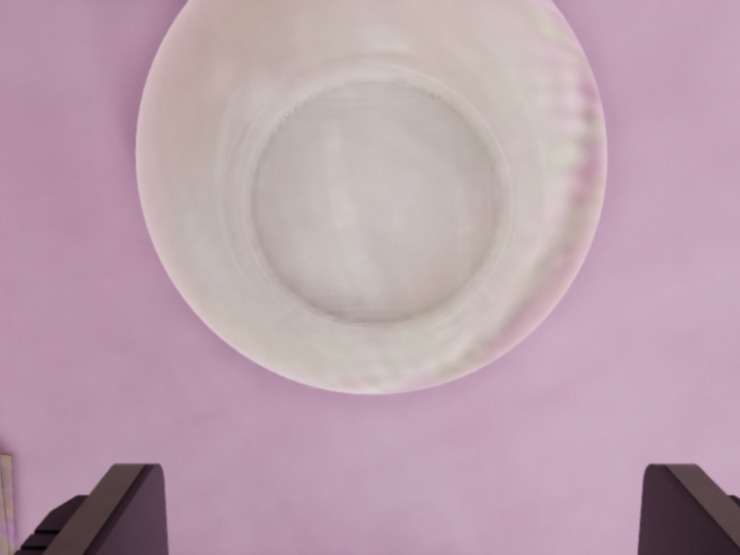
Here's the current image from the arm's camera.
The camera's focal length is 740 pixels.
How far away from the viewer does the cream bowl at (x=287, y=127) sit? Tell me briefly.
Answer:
Somewhere near 5.6 inches.
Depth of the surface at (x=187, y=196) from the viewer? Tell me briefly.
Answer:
I'd say 5.9 inches.
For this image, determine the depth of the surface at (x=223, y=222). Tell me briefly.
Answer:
Around 5.8 inches.
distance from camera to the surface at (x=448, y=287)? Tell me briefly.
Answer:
6.0 inches.
